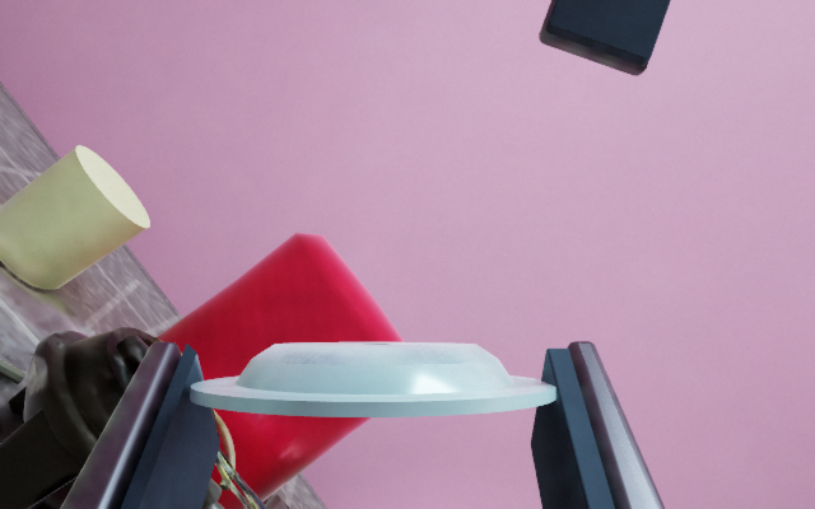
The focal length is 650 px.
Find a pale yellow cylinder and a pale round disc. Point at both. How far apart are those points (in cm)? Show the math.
Pale yellow cylinder: at (83, 192), depth ~ 44.8 cm
Pale round disc: at (273, 376), depth ~ 8.0 cm
Offset in the image plane ~ 21.4 cm
Depth offset = 44.8 - 8.0 = 36.8 cm
Total distance = sqrt(offset in the image plane**2 + depth offset**2) = sqrt(21.4**2 + 36.8**2) = 42.6 cm
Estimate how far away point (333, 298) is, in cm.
46.0
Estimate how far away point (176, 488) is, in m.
0.084
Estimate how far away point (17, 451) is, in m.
0.299
